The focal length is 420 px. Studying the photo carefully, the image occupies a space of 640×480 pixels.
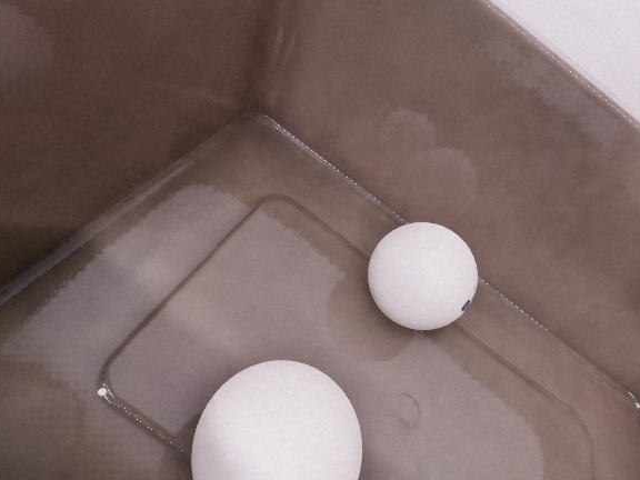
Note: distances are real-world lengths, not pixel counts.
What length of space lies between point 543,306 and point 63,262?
19.9 centimetres

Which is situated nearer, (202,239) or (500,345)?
(202,239)

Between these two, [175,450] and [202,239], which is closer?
[175,450]

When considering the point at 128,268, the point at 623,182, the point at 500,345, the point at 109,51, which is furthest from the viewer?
the point at 500,345

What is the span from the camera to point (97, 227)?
13.4 cm

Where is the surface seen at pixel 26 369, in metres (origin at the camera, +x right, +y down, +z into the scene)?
(-0.073, 0.032, 0.106)

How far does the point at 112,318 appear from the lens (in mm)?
122

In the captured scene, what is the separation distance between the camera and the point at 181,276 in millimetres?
138

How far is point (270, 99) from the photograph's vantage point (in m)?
0.193

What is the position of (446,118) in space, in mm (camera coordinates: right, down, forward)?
(52, -51, 174)

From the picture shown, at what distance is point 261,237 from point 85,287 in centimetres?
6.0

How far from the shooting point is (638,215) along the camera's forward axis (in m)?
0.168

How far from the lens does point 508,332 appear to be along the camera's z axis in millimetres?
194

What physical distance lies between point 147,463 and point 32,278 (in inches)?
2.33

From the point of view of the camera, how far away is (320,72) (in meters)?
0.182

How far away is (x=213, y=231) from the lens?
0.153 m

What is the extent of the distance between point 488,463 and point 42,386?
14.2 cm
